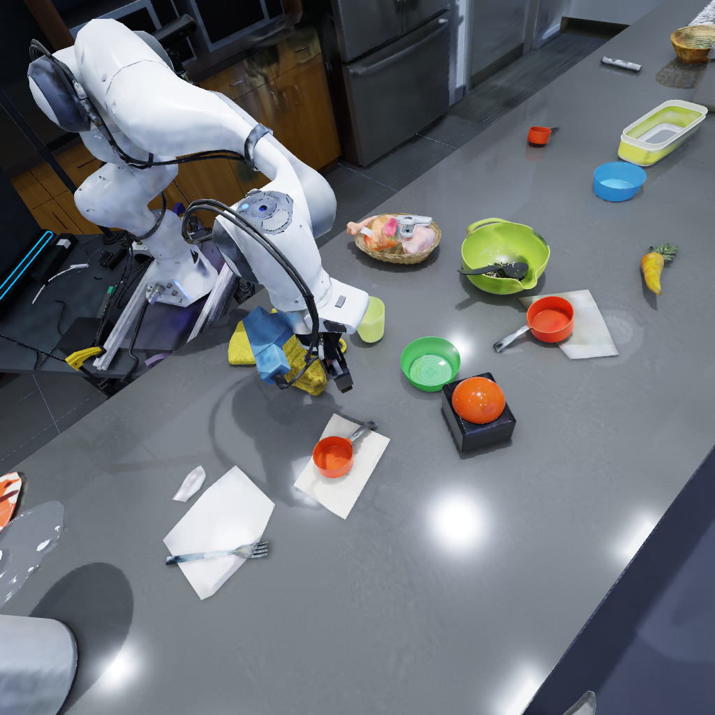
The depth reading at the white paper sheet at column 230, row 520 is 768 mm.
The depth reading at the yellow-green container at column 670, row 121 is 1211 mm.
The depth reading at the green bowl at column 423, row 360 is 896 mm.
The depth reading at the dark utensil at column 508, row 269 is 983 mm.
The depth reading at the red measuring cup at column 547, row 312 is 897 mm.
